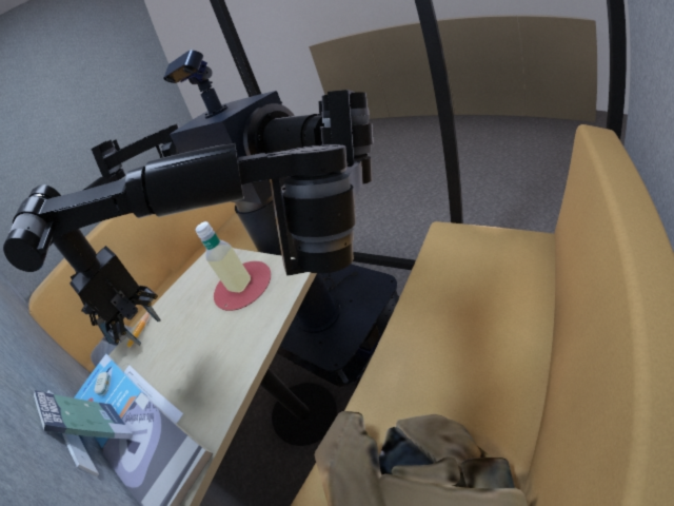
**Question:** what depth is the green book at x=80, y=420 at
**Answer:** I'd estimate 43.8 cm.

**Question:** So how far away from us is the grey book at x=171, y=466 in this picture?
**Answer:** Around 45.1 cm.

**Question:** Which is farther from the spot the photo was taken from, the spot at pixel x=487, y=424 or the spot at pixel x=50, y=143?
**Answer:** The spot at pixel x=50, y=143 is farther.

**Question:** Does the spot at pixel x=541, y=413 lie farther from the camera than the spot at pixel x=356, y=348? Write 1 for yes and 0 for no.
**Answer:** 0

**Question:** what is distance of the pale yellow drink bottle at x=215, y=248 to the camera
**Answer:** Its depth is about 72.2 cm.

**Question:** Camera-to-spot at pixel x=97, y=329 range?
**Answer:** The spot at pixel x=97, y=329 sits about 116.3 cm away.

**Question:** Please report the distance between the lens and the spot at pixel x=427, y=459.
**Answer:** Estimated at 56.9 cm.

